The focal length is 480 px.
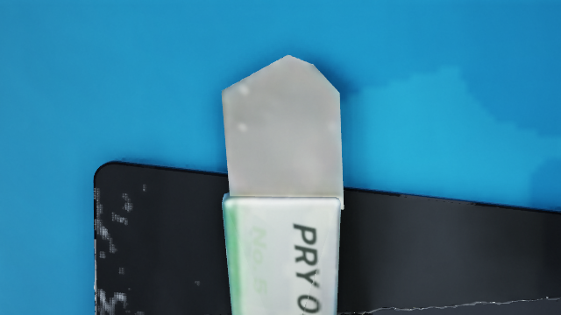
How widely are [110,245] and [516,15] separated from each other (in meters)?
0.090

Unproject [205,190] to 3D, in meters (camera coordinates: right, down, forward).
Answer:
(-0.015, 0.006, 0.095)

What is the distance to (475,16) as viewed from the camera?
8.6 centimetres

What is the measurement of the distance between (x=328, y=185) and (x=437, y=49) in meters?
0.032

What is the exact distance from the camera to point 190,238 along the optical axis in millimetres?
99

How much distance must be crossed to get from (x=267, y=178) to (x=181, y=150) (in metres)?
0.018

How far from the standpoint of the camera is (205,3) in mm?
85

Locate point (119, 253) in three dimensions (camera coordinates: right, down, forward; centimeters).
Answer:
(-3.3, 2.0, 10.0)

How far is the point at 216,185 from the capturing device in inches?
3.74

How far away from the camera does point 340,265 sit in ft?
0.335

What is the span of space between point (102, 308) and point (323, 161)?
59 mm

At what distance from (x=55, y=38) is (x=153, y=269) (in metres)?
0.050

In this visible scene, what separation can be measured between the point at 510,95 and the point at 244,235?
58mm

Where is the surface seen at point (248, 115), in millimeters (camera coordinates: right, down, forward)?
(-6, -8, 88)

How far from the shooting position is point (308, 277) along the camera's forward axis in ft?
0.320

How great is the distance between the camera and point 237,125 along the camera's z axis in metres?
0.088

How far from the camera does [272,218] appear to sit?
3.64 inches

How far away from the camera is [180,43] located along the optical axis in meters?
0.088
